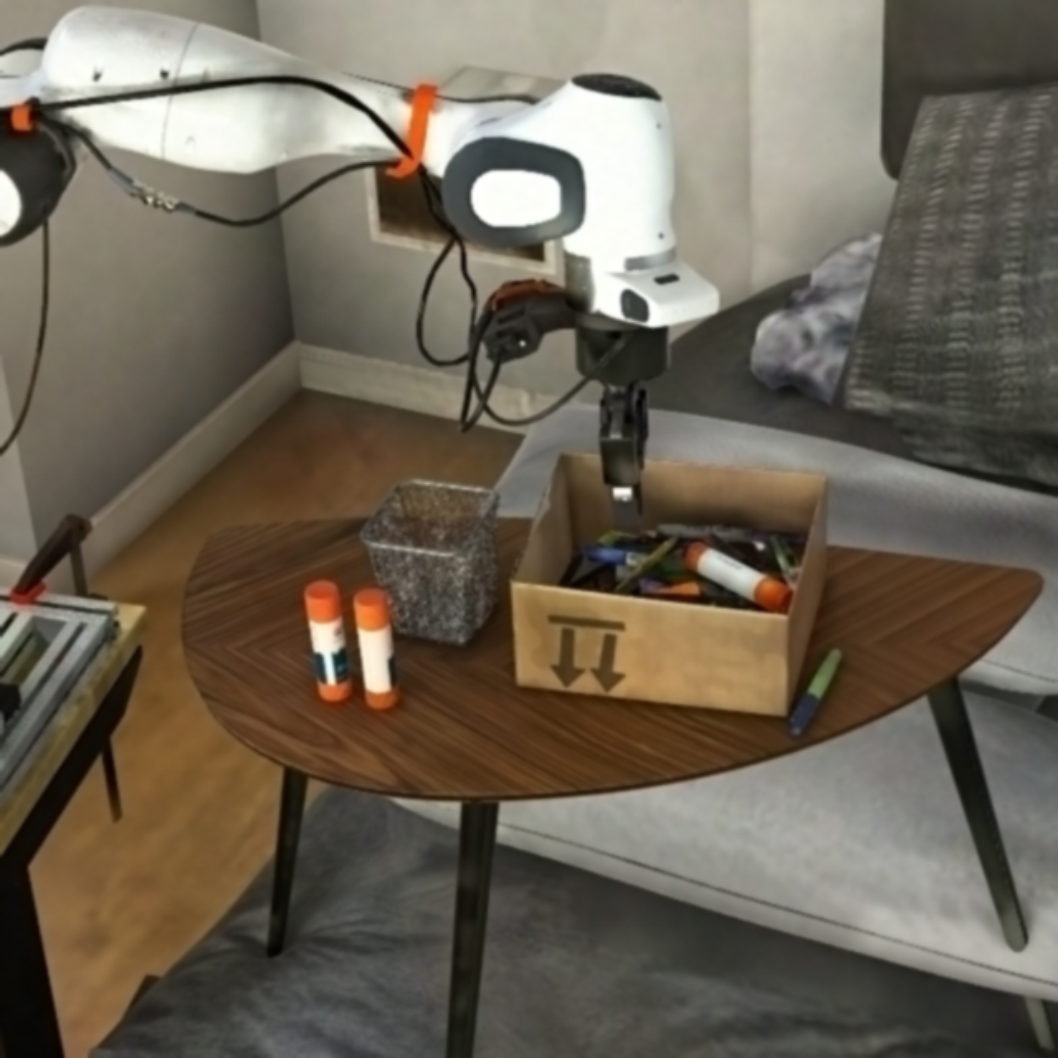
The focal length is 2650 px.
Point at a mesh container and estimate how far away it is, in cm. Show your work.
Location: (463, 620)
Opposite edges: (426, 639), (431, 479)
Size in pixels = √((431 − 426)² + (639 − 479)²) = 160 px
Real size ≈ 13.7 cm
Distance from the camera = focal length × real size / size in pixels = 2650 × 13.7 / 160 = 226.9 cm
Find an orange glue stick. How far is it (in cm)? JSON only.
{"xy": [331, 663], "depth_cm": 219.1}
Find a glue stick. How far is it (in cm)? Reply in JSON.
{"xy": [752, 586], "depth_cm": 219.2}
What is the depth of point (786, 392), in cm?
358.0
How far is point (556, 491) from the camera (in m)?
2.29
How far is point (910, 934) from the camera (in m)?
2.49
